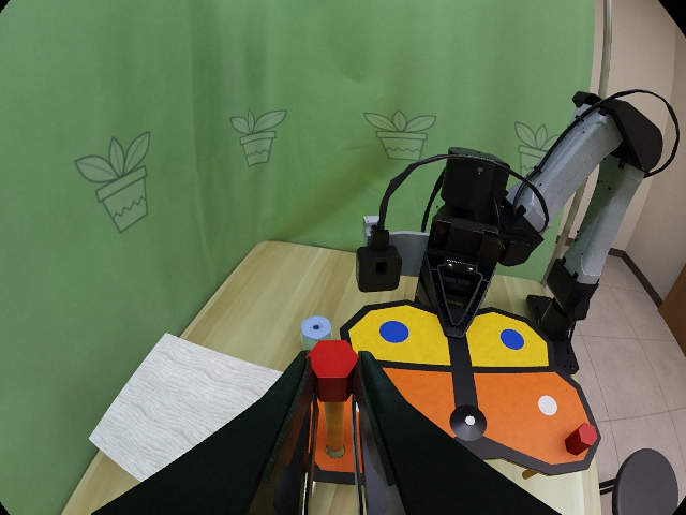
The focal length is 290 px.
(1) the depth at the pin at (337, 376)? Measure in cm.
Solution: Maybe 8.1 centimetres.
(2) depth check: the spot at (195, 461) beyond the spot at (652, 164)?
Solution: No.
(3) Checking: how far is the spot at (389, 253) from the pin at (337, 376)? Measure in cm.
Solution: 20.2 centimetres
